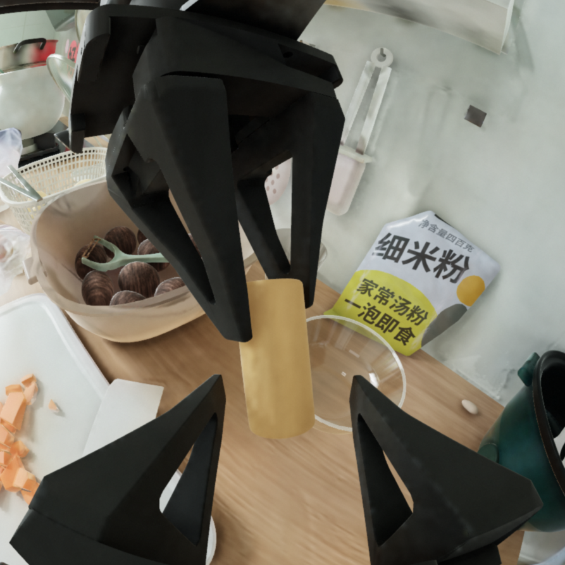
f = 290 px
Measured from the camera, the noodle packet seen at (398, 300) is 0.320 meters away.
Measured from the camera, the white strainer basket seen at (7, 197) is 0.282 meters away.
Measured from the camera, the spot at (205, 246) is 0.075 meters away.
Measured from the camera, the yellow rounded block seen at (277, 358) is 0.090 meters away.
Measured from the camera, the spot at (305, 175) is 0.093 meters away.
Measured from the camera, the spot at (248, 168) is 0.114 meters away.
